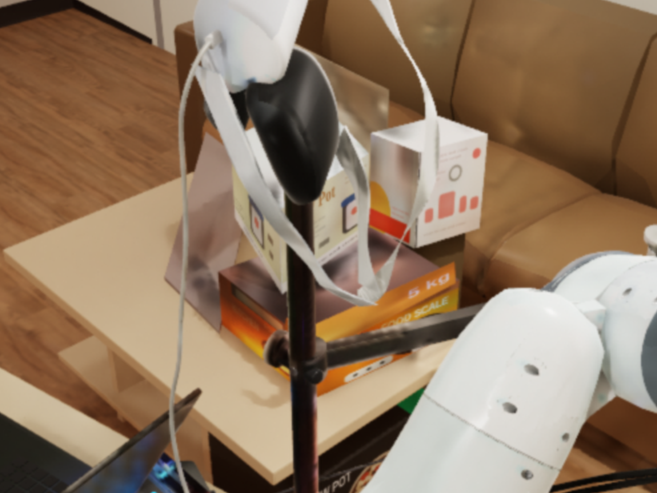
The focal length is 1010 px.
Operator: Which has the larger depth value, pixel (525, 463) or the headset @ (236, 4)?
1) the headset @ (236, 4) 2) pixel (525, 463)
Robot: 1
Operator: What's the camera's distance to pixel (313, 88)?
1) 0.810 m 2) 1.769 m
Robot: 1
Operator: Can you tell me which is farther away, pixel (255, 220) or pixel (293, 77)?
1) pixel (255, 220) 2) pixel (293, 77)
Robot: 1
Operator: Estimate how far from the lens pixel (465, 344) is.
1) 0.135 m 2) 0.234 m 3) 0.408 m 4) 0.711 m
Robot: 4
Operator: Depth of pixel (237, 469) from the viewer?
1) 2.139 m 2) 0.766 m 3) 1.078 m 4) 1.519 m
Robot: 1
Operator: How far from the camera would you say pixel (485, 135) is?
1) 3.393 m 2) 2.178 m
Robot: 2
